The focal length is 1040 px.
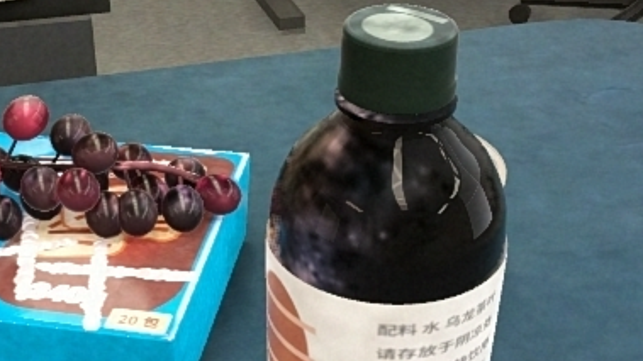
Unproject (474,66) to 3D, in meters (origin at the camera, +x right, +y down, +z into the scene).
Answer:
(0.100, -0.075, 0.690)

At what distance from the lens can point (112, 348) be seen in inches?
14.56

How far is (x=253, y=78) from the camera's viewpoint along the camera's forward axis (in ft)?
2.189

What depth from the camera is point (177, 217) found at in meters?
0.415

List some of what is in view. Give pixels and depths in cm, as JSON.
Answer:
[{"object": "dark bottle", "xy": [379, 311], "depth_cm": 26.7}]

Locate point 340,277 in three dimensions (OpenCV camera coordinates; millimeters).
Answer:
(5, 25, 266)

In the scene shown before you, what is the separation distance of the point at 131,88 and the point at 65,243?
0.252m

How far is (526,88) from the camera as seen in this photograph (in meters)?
0.663

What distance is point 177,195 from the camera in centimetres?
41.7

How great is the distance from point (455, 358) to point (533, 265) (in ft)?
0.734

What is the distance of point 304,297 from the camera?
27.5 centimetres

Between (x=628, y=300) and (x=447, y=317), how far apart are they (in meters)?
0.229

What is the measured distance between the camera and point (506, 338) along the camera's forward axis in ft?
1.473

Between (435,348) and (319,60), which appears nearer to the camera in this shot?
(435,348)

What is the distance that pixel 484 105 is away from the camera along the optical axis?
2.103 feet

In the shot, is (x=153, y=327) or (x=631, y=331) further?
(x=631, y=331)

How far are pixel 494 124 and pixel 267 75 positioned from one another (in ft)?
0.495

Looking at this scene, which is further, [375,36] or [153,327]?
[153,327]
